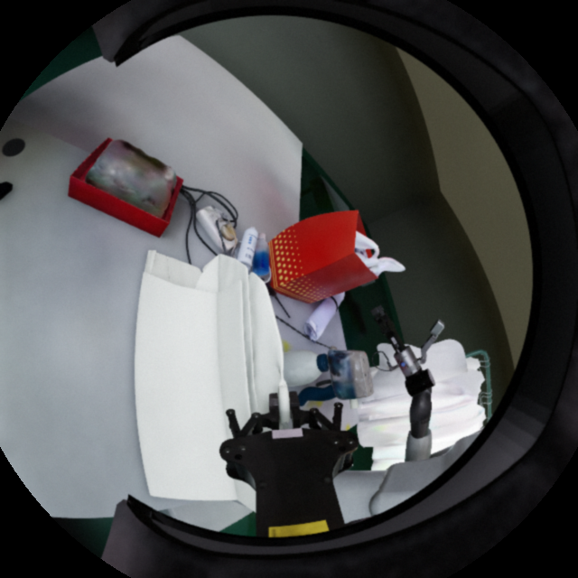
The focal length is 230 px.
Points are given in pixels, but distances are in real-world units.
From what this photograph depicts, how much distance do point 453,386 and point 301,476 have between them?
993 mm

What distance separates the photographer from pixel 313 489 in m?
0.087

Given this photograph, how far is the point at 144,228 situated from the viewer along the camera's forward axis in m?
0.357

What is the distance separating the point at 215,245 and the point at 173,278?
155mm

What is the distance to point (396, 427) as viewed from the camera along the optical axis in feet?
2.313

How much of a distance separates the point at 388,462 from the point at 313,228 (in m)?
1.111

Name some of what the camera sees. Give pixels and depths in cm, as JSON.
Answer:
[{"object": "plastic bag", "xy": [131, 164], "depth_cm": 29.6}, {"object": "red gift bag", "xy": [312, 268], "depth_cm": 55.4}, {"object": "white bottle", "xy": [250, 244], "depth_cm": 54.9}, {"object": "handheld appliance", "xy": [358, 377], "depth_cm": 42.1}, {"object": "white roll", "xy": [312, 331], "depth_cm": 68.8}]

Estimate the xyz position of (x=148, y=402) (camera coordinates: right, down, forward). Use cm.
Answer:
(-20.0, 16.1, 25.1)

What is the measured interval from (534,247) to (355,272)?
0.583 metres

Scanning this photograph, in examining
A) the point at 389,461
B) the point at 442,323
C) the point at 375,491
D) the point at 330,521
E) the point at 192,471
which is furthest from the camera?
the point at 389,461

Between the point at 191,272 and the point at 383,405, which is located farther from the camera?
the point at 383,405

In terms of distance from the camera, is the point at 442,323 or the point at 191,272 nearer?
the point at 191,272

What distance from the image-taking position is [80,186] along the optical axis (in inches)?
9.13

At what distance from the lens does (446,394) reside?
71.2 centimetres

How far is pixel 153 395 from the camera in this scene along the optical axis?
10.13 inches

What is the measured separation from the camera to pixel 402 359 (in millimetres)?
556

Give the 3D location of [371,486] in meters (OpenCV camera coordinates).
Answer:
(0.169, 0.403, 0.317)

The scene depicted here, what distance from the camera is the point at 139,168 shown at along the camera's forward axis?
310 mm
